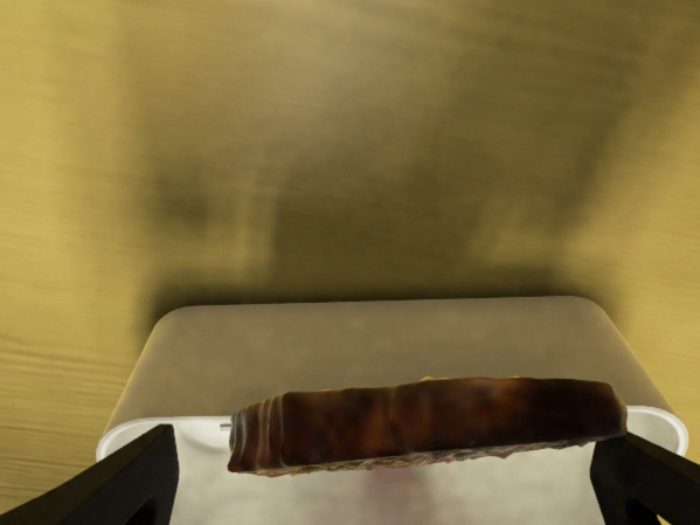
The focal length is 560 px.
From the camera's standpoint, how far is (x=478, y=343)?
0.160 m

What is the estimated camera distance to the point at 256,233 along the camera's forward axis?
0.167m

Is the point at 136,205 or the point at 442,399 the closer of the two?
the point at 442,399

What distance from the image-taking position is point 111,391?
20.3 cm

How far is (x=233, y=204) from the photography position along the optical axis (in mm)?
162

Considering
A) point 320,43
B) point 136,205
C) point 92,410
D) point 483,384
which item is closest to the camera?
point 483,384

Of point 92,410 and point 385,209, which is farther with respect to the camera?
point 92,410

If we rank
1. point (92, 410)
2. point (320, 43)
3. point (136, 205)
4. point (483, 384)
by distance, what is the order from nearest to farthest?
point (483, 384), point (320, 43), point (136, 205), point (92, 410)

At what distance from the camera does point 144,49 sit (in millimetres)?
138

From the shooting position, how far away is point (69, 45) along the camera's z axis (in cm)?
13.7

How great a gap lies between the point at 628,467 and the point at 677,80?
0.099m

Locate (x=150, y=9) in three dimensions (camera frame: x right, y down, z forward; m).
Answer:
(-0.048, -0.060, 0.133)

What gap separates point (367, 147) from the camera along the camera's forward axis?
15.3cm

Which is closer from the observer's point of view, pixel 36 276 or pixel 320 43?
pixel 320 43

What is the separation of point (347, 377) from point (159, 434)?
55 millimetres

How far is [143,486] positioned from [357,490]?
0.116m

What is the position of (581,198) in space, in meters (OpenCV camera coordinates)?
(0.067, -0.019, 0.163)

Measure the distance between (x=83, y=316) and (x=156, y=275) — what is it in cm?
3.1

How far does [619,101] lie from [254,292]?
0.118 meters

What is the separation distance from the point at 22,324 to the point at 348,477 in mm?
125

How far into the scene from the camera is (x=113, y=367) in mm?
196

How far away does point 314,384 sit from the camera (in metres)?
0.147

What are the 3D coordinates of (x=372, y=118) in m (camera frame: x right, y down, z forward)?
(0.006, -0.038, 0.149)
